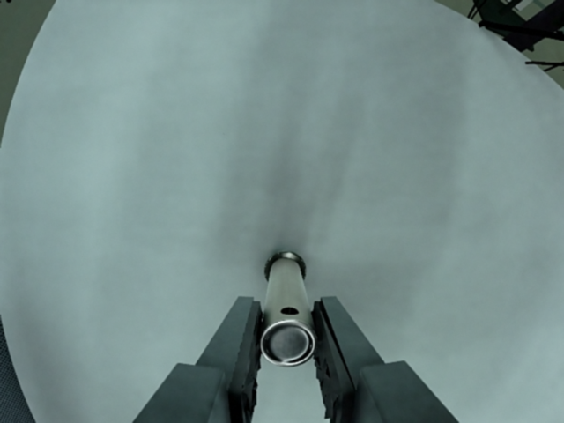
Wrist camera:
distance camera to pixel [248, 288]: 12cm
pixel [209, 48] depth (from camera): 11cm
true distance pixel [209, 48] to pixel [135, 273]: 12cm
dist pixel [456, 177] to pixel [274, 3]: 14cm
